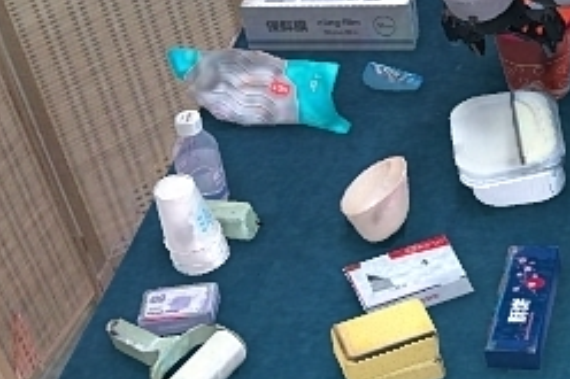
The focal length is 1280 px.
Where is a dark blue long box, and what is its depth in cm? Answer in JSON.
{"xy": [538, 290], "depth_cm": 141.6}
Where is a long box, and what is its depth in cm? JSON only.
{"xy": [389, 28], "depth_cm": 186.5}
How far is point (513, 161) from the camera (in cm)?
151.0
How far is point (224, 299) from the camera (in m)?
1.55
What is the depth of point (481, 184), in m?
1.51
